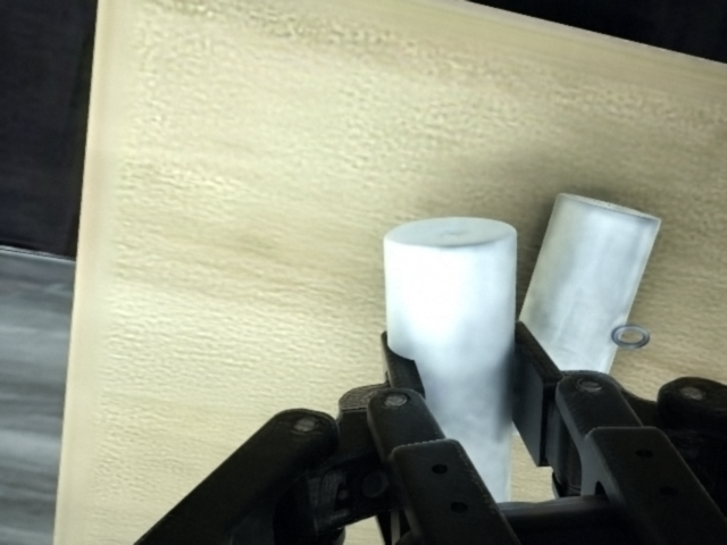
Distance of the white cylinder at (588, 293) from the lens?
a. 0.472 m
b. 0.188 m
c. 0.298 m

b.

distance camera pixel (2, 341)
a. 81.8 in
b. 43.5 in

b.

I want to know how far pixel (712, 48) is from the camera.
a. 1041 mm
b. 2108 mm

a.

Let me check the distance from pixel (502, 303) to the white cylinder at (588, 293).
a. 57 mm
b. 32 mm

a.

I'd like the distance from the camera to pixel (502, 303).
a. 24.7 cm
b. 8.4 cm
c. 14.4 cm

c.

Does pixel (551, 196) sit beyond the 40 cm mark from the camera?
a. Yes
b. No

b.

